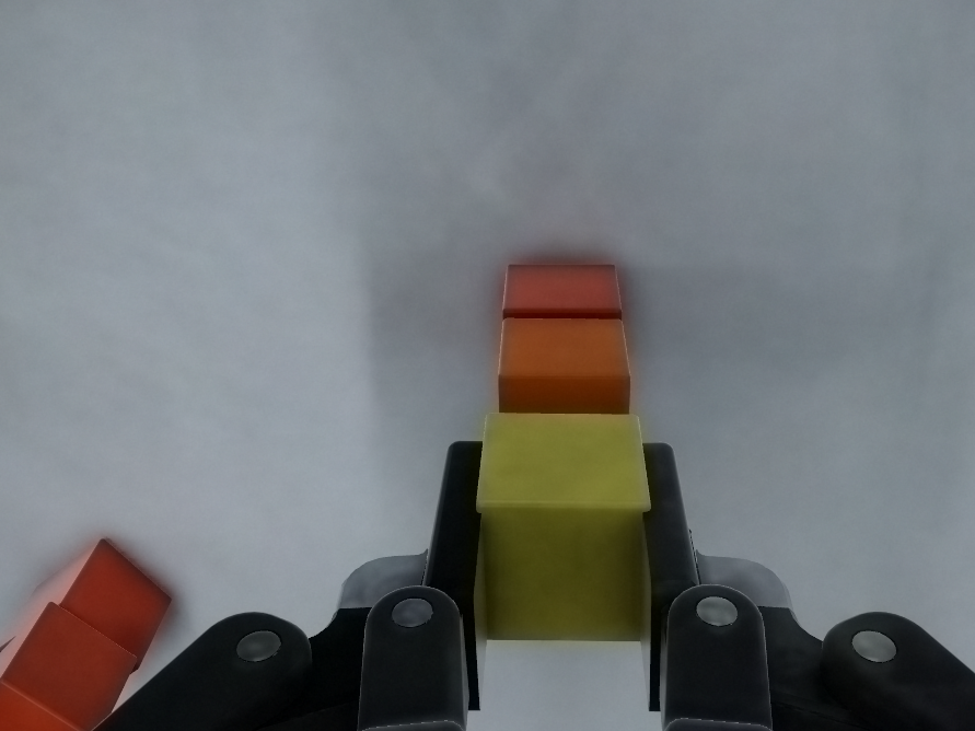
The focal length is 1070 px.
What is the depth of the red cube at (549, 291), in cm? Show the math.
Physical size ≈ 2.5 cm
Edges: (504, 292), (619, 291)
Apparent size = √((619 − 504)² + (292 − 291)²) = 115 px
Distance = focal length × physical size / apparent size = 1070 × 2.5 / 115 = 23.3 cm
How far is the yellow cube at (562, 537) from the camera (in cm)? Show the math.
Physical size ≈ 3.5 cm
Edges: (561, 641), (564, 413)
Apparent size = √((564 − 561)² + (641 − 413)²) = 228 px
Distance = focal length × physical size / apparent size = 1070 × 3.5 / 228 = 16.4 cm
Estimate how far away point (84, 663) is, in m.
0.248
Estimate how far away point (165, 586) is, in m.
0.285
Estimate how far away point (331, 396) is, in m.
0.265
